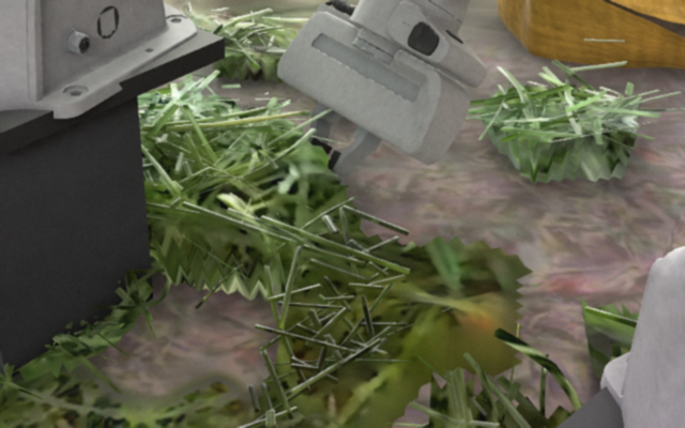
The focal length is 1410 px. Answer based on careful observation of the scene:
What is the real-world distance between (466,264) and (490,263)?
0.069 ft

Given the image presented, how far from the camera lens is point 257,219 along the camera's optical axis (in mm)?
1092

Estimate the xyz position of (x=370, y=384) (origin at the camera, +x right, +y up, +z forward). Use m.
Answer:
(0.020, -0.120, 0.990)

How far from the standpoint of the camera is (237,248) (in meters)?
1.081

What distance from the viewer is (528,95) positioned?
1.284 metres

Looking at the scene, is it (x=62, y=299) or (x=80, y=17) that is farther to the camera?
(x=62, y=299)

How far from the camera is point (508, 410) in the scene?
2.986ft

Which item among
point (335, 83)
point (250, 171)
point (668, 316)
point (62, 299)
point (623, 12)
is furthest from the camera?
point (623, 12)

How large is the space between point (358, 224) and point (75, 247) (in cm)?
23.9

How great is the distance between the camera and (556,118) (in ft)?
4.158

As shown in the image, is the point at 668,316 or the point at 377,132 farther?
the point at 377,132

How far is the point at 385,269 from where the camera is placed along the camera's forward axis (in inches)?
42.63

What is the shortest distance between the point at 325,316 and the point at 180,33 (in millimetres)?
234

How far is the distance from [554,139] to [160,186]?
1.172 ft

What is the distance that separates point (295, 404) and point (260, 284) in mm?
138

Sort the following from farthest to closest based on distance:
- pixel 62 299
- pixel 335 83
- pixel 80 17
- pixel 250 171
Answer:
pixel 335 83 → pixel 250 171 → pixel 62 299 → pixel 80 17

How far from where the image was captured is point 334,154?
1.227 metres

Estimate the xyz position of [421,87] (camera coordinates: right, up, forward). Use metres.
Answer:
(0.066, 0.106, 1.175)

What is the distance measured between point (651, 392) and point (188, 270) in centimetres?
54.1

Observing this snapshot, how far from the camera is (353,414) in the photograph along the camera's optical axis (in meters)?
0.971

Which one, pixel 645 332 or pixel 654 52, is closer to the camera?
pixel 645 332

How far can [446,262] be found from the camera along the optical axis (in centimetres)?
111.8

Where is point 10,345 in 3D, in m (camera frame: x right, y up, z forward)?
(-0.236, -0.093, 1.000)
